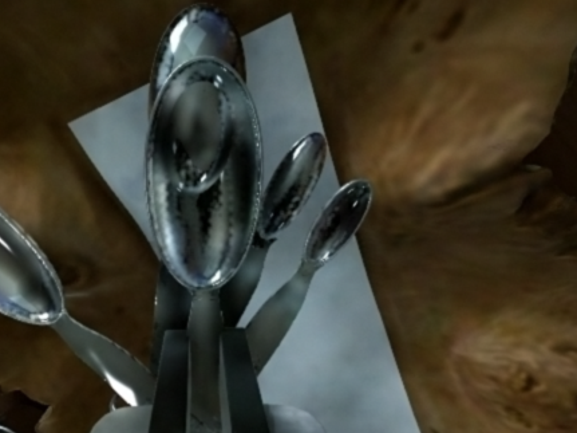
> Figure out whether the spot at (212, 262) or the spot at (509, 132) is nearer the camera.
a. the spot at (212, 262)
b. the spot at (509, 132)
a.
> Figure out whether the spot at (145, 26) or the spot at (469, 212) is nearer the camera.
a. the spot at (469, 212)
b. the spot at (145, 26)
b.
> Figure out whether the spot at (292, 178) or the spot at (443, 43) is nearer the camera.
a. the spot at (292, 178)
b. the spot at (443, 43)
a.
> Find the distance between the spot at (540, 36) and the camera.
a. 5.4 centimeters
b. 20.1 centimeters
c. 10.4 centimeters
c.
